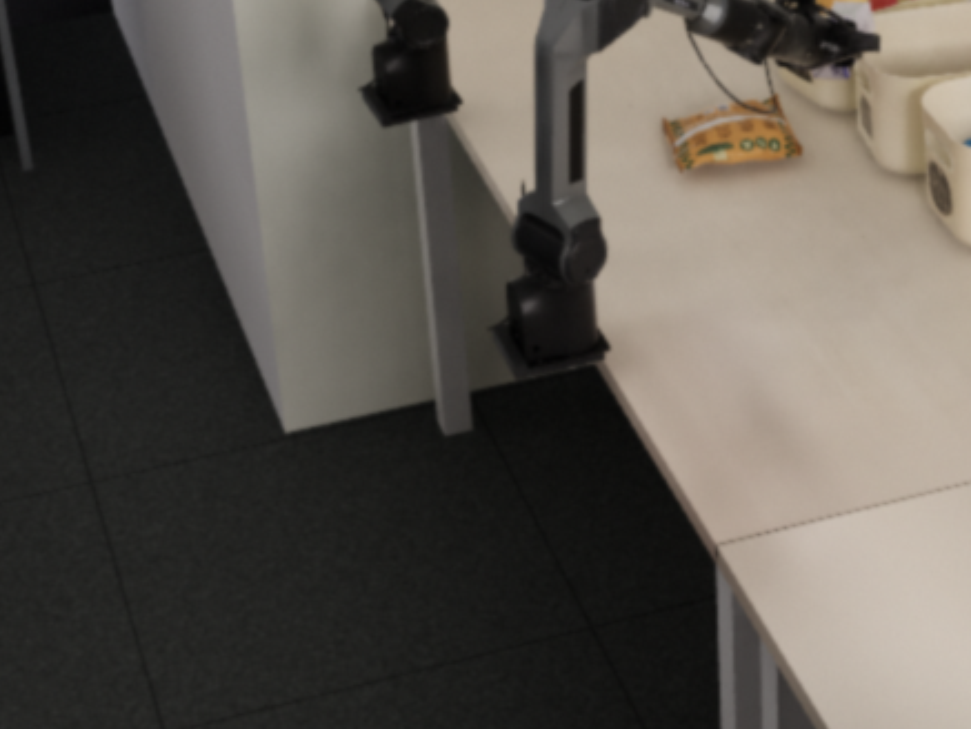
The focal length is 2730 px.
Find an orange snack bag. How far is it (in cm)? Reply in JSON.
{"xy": [758, 141], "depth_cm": 334.1}
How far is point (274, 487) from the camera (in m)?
4.093
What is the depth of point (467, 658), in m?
3.729
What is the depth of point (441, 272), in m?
4.041
